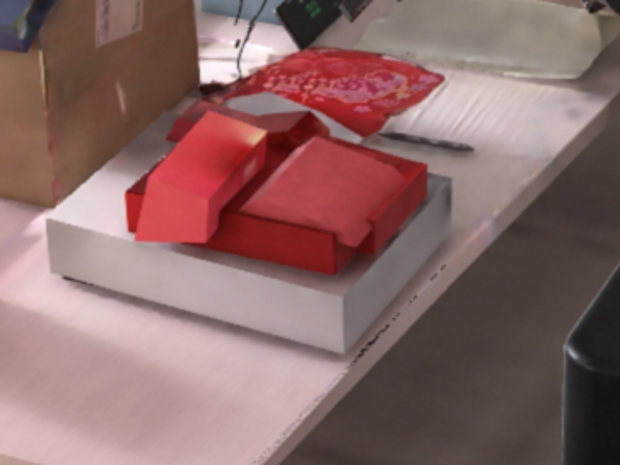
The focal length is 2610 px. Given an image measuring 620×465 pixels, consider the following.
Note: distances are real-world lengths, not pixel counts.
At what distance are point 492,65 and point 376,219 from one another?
0.709 m

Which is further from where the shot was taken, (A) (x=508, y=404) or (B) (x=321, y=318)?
(A) (x=508, y=404)

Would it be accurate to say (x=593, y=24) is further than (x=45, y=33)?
Yes

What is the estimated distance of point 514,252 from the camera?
4.660m

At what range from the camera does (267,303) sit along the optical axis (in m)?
2.980

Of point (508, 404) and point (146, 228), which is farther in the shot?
point (508, 404)

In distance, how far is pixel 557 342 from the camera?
4385 mm

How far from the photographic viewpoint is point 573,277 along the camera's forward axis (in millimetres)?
4573

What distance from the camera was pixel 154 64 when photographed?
136.54 inches

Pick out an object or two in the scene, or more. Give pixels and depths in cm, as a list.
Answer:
- black smartphone (304, 19): 370.7 cm
- red open box (350, 199): 297.8 cm
- flat box (86, 235): 307.6 cm
- flat bag (530, 53): 363.6 cm

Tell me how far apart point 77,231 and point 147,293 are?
0.365 ft

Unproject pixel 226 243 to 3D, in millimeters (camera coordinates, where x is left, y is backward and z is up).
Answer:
(96, -3000, -13)

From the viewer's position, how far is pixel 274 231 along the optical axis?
296.1 centimetres

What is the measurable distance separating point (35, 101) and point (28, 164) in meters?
0.093

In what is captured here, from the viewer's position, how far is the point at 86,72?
3305 millimetres

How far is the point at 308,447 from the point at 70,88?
41.24 inches

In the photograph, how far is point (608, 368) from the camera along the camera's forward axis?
372.0cm

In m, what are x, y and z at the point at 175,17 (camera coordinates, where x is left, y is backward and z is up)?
(0.181, -3.498, 0.287)
